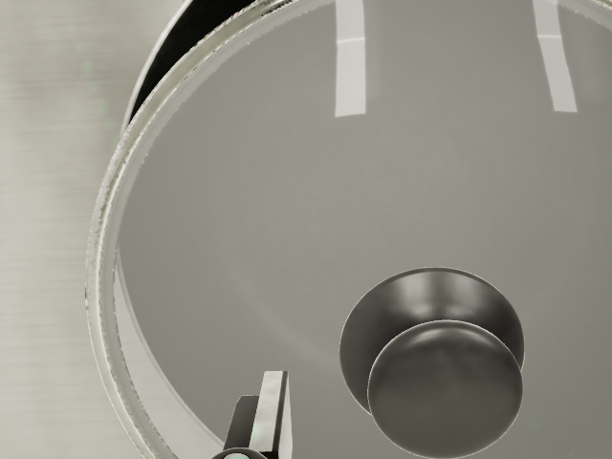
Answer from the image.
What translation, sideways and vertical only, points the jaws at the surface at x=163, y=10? 0.117 metres to the left; 0.127 metres up
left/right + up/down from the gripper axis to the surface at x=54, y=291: 0.188 metres to the left; 0.027 metres down
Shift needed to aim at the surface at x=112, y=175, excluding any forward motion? 0.105 metres to the left; 0.054 metres up
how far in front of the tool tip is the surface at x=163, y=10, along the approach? roughly 0.157 metres
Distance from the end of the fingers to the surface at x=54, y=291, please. roughly 0.247 metres
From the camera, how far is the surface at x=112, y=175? roughly 0.188 metres
